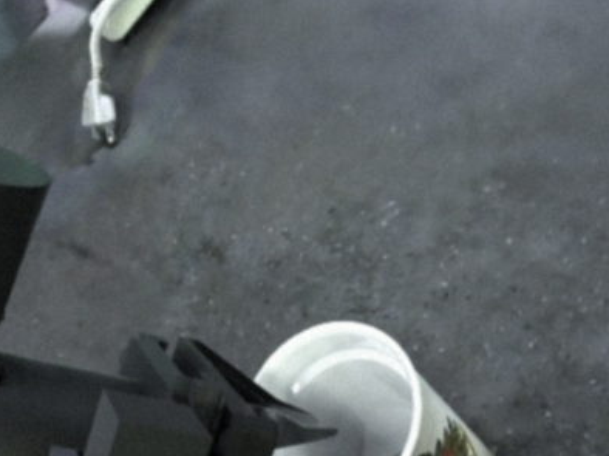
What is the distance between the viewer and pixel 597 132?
1.954 ft

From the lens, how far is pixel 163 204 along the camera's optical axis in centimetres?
76.2

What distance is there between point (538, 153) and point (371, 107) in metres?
0.138

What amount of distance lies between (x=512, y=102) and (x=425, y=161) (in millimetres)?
67

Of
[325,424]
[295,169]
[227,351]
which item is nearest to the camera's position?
[325,424]

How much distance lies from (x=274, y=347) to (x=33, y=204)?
1.227 ft

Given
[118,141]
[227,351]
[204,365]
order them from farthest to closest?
[118,141] > [227,351] > [204,365]

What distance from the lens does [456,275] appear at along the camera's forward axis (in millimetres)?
599

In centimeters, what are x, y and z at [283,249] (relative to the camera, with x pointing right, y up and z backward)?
(-1.5, -1.5, -67.9)

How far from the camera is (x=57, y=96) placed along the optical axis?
0.902m

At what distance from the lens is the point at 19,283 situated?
0.809 m

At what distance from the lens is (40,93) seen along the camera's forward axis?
3.015 feet

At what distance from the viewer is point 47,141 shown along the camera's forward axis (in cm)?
87.9

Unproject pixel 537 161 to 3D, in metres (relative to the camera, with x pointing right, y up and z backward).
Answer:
(0.145, 0.041, -0.607)

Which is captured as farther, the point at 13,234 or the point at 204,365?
the point at 204,365

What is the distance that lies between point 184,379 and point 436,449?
164 mm

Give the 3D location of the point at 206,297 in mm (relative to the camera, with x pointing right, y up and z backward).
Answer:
(-72, -51, -695)

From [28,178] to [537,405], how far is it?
34.5 cm

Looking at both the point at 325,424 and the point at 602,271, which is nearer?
the point at 325,424

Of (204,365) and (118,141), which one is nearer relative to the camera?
(204,365)

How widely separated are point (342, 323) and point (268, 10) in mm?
427

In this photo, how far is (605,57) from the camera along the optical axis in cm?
61.7

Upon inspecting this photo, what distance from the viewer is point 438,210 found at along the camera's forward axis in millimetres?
628
